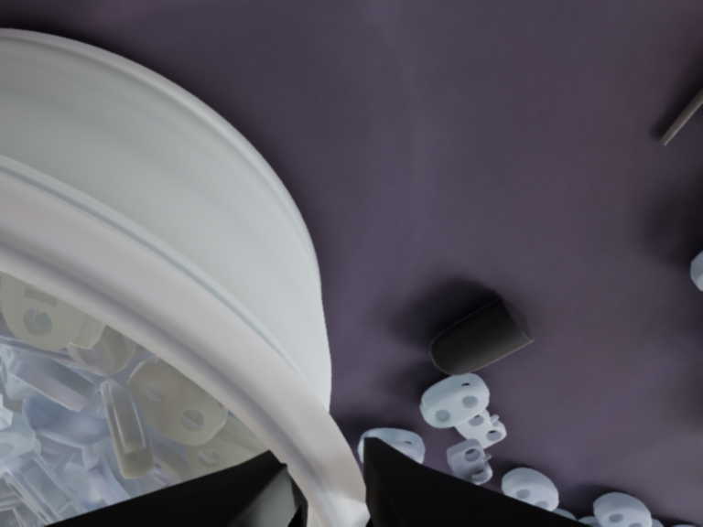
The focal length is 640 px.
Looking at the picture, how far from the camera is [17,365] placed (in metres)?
0.132

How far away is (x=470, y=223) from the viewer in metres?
0.171

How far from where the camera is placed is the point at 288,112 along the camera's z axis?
0.153m

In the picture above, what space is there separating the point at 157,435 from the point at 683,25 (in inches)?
5.83

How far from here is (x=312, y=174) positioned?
16.2 centimetres

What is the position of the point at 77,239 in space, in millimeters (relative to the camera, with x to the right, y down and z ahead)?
(-33, -3, 77)

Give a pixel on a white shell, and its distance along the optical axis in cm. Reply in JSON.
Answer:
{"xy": [447, 406], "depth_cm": 20.0}

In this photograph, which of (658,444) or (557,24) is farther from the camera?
(658,444)

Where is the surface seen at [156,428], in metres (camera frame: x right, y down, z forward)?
(-0.042, 0.036, 0.138)

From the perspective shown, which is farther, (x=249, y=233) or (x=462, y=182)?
(x=462, y=182)

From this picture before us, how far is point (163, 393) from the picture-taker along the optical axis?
0.453 ft

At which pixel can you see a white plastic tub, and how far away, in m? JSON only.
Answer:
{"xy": [161, 170], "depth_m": 0.111}

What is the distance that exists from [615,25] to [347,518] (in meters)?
0.117

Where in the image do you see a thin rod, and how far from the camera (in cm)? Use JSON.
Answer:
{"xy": [675, 126], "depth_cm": 15.3}

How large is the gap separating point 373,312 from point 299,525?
0.273ft

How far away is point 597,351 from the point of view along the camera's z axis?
197 mm

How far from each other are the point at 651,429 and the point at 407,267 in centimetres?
10.9

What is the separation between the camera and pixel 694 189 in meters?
0.165

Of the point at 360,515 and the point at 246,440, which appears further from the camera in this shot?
the point at 246,440

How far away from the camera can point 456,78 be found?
148 mm
